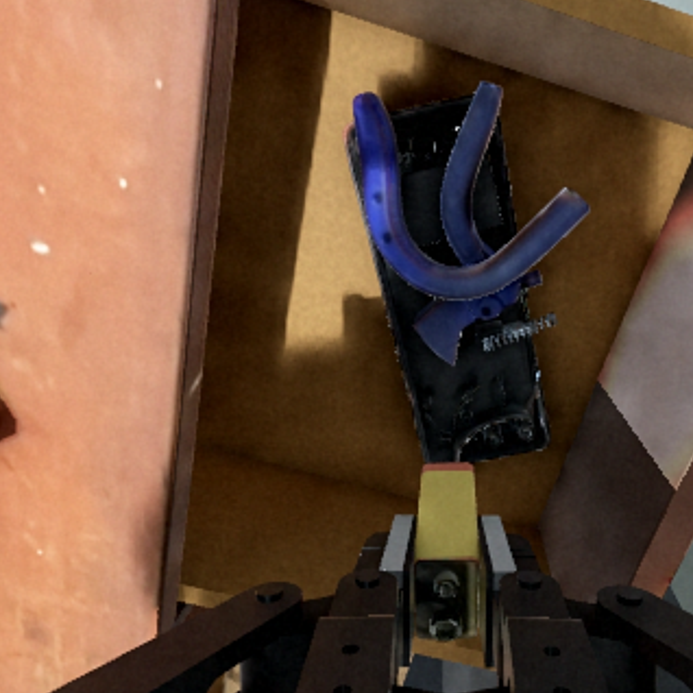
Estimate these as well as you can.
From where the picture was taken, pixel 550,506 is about 32 cm away.
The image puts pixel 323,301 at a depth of 31 cm.
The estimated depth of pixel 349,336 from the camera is 32 cm.
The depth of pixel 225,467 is 34 cm.
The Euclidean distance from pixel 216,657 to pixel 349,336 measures 24 cm.
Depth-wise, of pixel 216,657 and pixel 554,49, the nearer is pixel 216,657.
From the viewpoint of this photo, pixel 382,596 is 10 cm away.
